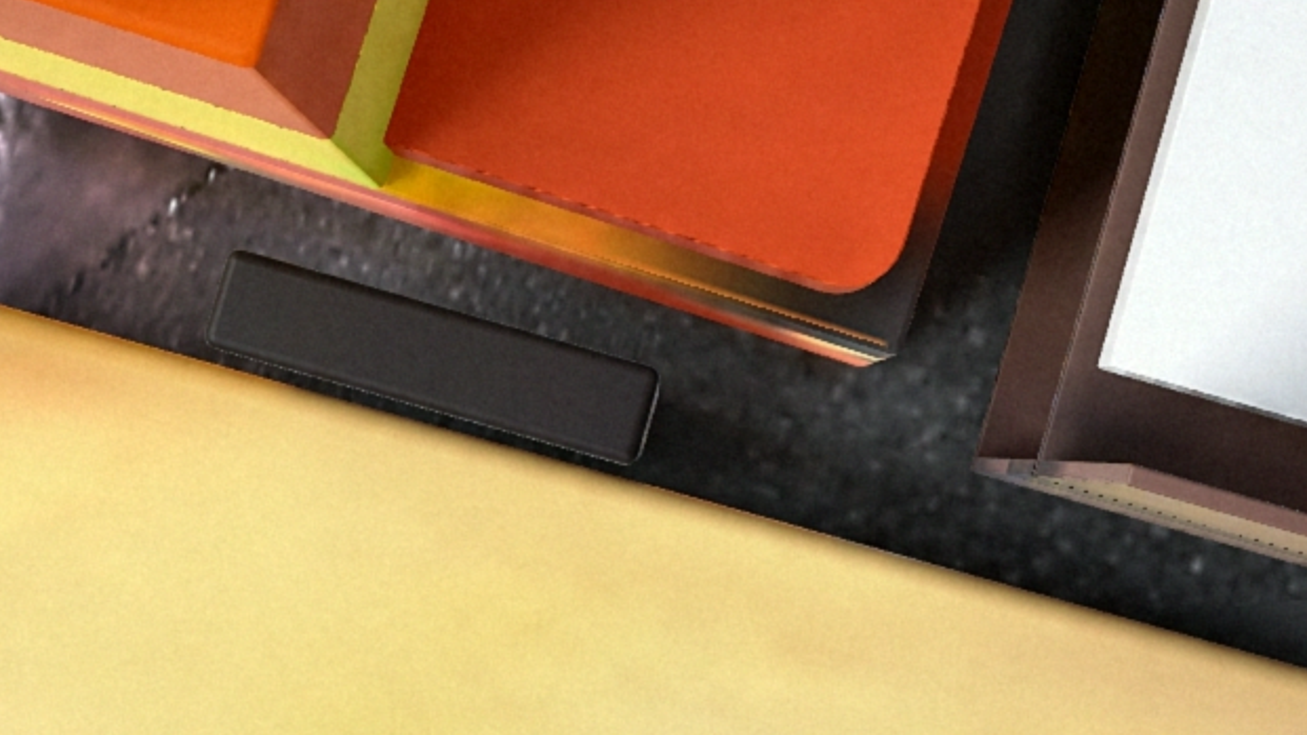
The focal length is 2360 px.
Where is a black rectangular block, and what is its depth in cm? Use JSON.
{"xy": [556, 378], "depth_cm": 34.2}
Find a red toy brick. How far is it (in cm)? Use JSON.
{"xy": [600, 104], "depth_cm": 38.5}
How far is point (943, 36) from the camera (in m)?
0.386
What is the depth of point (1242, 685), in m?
0.417
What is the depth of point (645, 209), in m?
0.384
